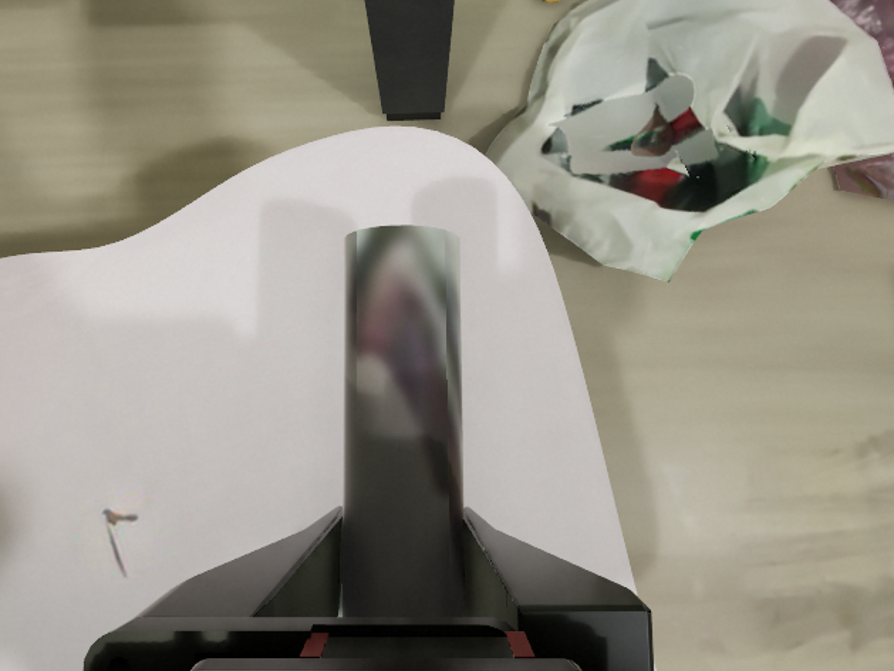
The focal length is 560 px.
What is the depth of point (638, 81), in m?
0.470
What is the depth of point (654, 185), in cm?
45.5
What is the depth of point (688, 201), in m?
0.444
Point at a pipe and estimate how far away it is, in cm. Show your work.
Position in the image: (388, 353)
Edge pixels: (342, 420), (462, 420)
Size in the image = 462 - 342 = 120 px
Physical size ~ 3.2 cm
Distance from the camera = focal length * physical size / size in the image = 560 * 3.2 / 120 = 14.9 cm
